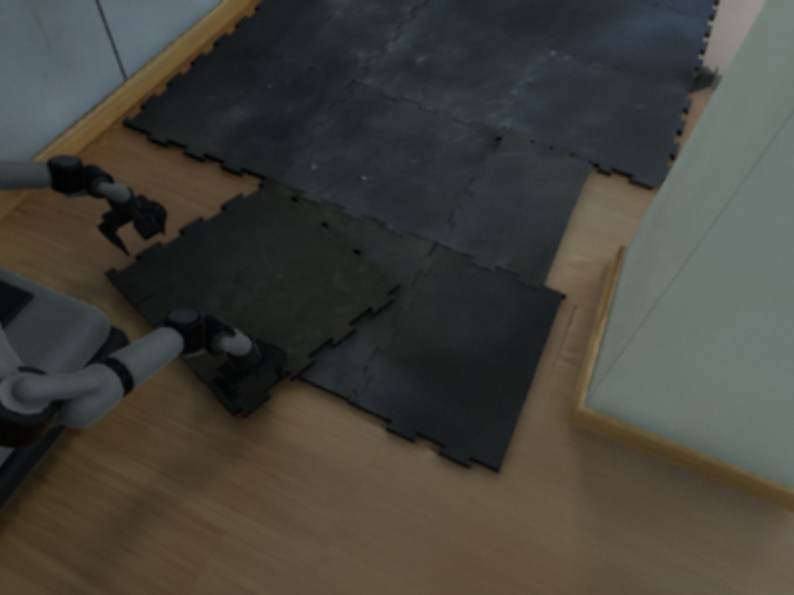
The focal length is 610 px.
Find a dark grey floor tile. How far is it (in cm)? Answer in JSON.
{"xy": [454, 324], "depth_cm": 139.2}
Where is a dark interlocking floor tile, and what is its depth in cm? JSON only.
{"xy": [273, 257], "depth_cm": 144.8}
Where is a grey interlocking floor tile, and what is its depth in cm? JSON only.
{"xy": [243, 118], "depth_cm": 174.8}
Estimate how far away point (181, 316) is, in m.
1.011
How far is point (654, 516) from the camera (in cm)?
118.8
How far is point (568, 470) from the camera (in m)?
1.231
